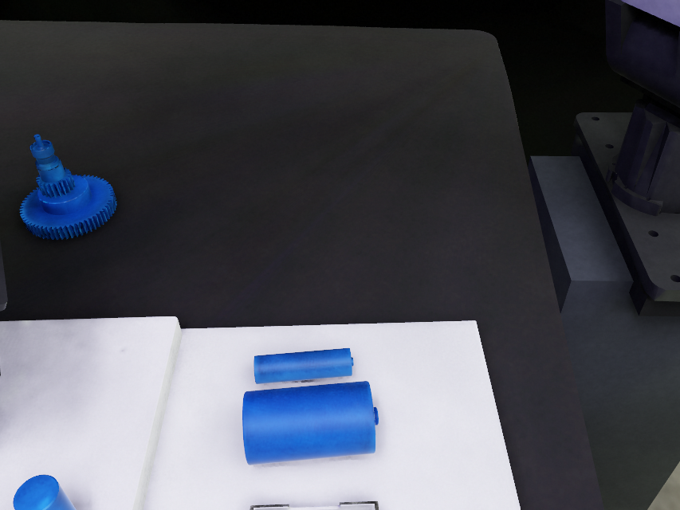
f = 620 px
Comparing how far the thick blue cylinder at (x=299, y=414) and the small blue toothed cylinder at (x=56, y=182) are from the camera, the farther is the small blue toothed cylinder.
Comparing how far the thin blue cylinder at (x=287, y=362) and the large blue gear at (x=41, y=209) are from the camera, the farther is the large blue gear.
Comparing how far pixel (x=74, y=321) and pixel (x=147, y=499) are from the camera, the farther is pixel (x=74, y=321).
Comparing how far pixel (x=15, y=196) and pixel (x=505, y=366) are from the camera, the farther is pixel (x=15, y=196).
Comparing how far pixel (x=288, y=370) and pixel (x=29, y=308) are from the camera, the farther is pixel (x=29, y=308).
The range from the camera to pixel (x=241, y=279) is 39.3 centimetres.
